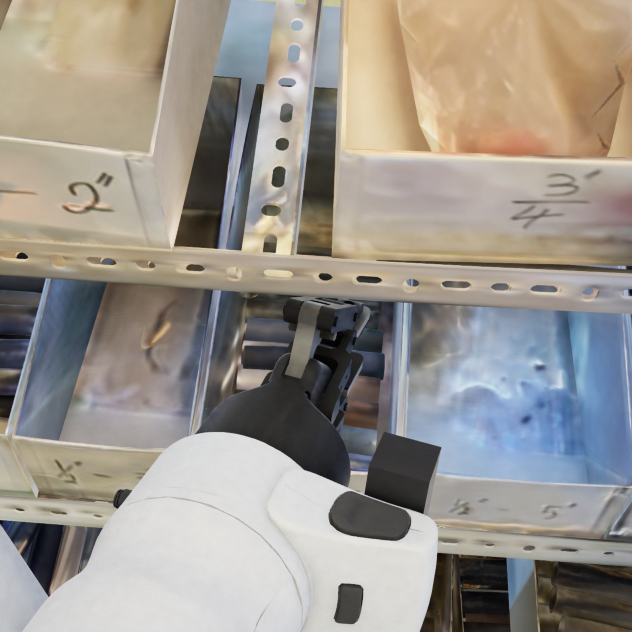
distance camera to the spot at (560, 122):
348 mm
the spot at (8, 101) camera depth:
423 mm
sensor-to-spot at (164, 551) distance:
326 mm
